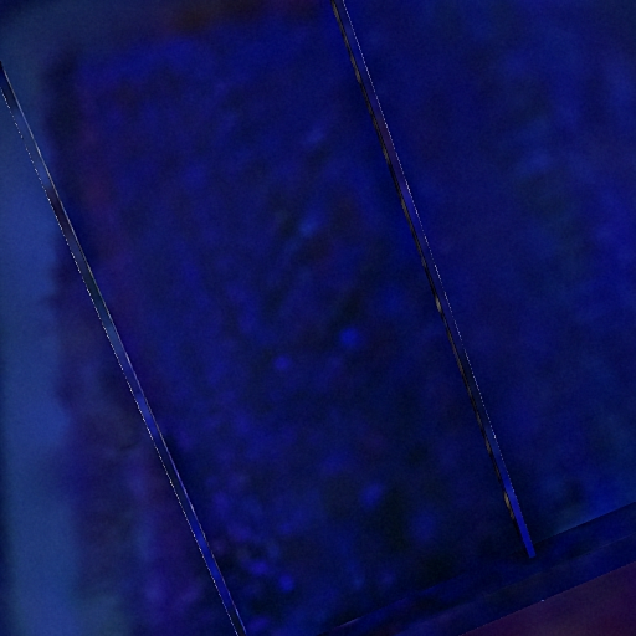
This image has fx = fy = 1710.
What is the depth value of pixel <169, 0> (inches)?
20.9
Need depth of pixel <359, 168> from the camera. [inches]
22.1
Could you estimate how far pixel <549, 149> is from the camera (inches)?
22.5
how far pixel <245, 441> from pixel <395, 340>
[inches]
2.4
What is the distance between the camera and pixel <558, 372> (inches)?
23.5
How far is pixel <595, 337> from me, looking through this camera (inches)?
23.5
